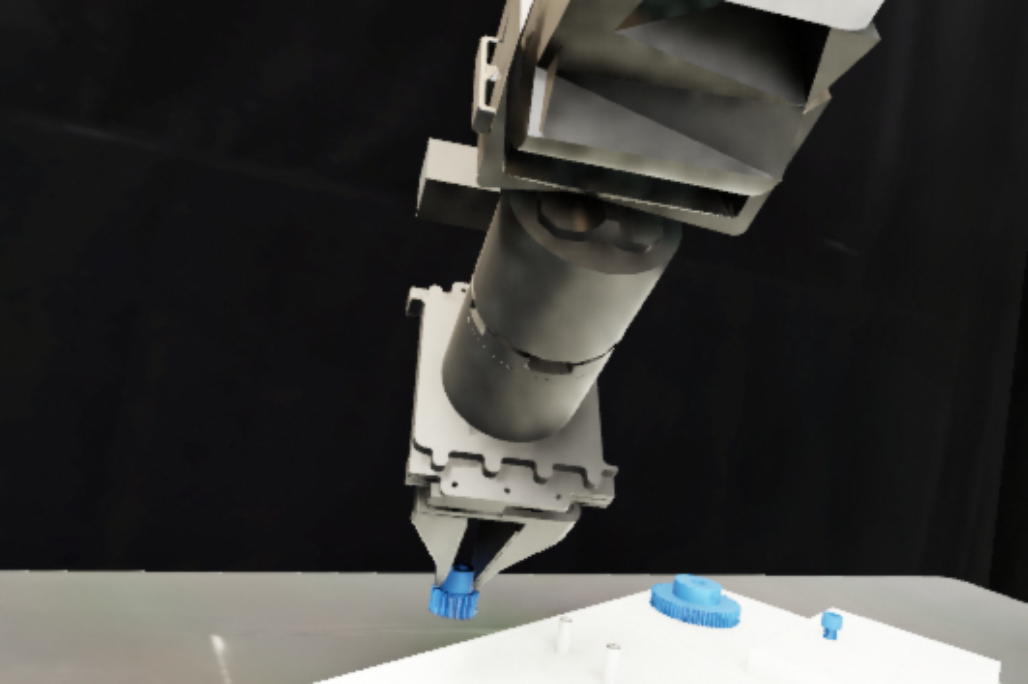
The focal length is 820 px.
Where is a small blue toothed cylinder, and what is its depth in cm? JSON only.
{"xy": [443, 599], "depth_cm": 36.8}
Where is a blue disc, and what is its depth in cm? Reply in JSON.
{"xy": [685, 605], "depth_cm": 55.3}
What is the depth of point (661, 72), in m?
0.192
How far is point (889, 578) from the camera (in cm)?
80.5
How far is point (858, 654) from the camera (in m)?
0.496
